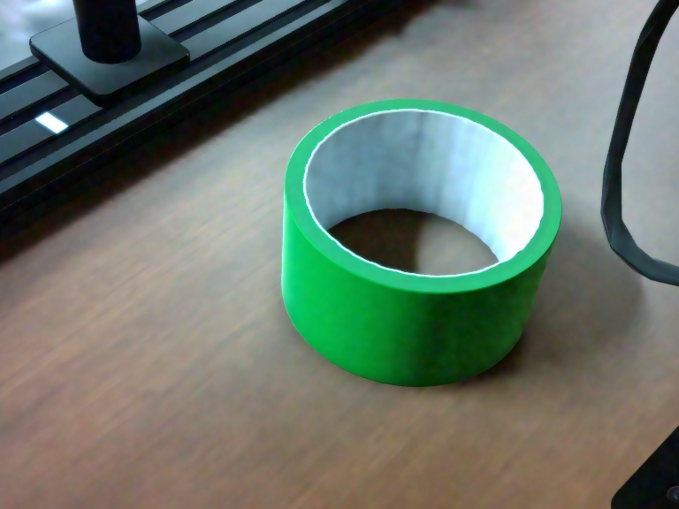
Determine whether the green tape roll is narrower than 4.6cm. Answer: No
Tell me the distance from the camera to the green tape roll. Answer in cm. Number only. Answer: 28.4
